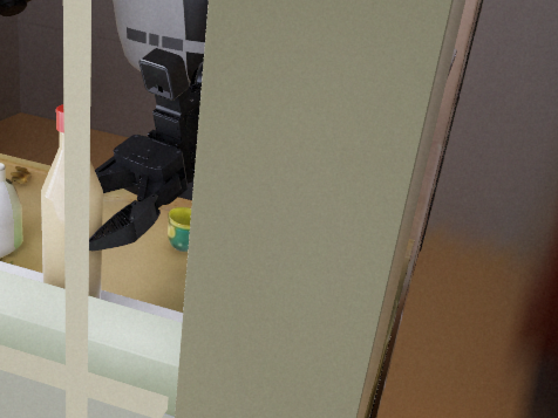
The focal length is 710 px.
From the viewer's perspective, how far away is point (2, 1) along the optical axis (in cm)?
164.8

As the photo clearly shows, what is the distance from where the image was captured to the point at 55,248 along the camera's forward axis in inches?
30.12

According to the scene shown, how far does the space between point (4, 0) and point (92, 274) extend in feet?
3.609

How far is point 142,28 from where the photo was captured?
1476mm

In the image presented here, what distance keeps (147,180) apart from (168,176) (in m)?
0.025

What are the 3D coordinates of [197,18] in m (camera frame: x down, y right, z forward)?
(-0.382, -0.163, 1.439)

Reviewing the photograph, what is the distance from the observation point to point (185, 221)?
4.281 feet

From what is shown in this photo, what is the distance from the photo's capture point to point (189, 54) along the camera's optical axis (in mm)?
1479

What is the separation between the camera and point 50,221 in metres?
0.754

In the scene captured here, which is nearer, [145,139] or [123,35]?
[145,139]

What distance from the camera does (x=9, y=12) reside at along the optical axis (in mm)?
1685

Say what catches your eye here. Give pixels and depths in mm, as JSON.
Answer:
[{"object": "white soap bottle", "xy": [6, 232], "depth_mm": 1161}]

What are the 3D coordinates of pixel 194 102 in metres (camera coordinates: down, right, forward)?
(-0.130, -0.104, 0.875)

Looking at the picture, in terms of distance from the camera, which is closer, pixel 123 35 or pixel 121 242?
pixel 121 242

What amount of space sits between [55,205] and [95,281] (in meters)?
0.107

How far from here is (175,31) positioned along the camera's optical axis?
1.455 meters

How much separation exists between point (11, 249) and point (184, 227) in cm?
28.9

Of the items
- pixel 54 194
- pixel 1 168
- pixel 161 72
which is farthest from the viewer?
pixel 1 168
